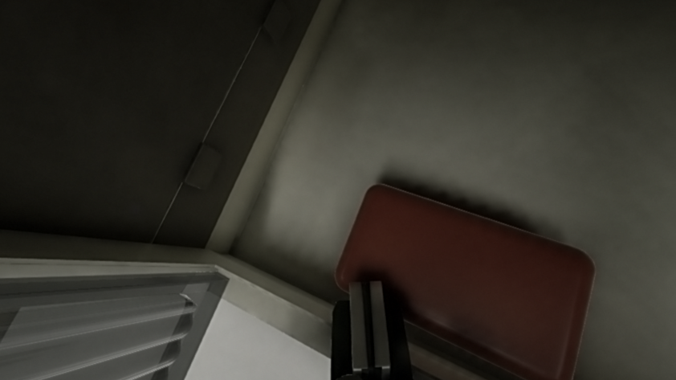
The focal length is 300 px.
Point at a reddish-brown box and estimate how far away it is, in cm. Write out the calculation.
Location: (482, 271)
Opposite edges: (447, 341), (494, 220)
Apparent span = √((494 − 447)² + (341 − 220)²) = 130 px
Actual span ≈ 5.3 cm
Distance = focal length × actual span / apparent span = 300 × 5.3 / 130 = 12.2 cm
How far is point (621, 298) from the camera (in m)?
0.135
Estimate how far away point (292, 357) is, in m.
0.171
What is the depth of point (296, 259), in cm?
18.0
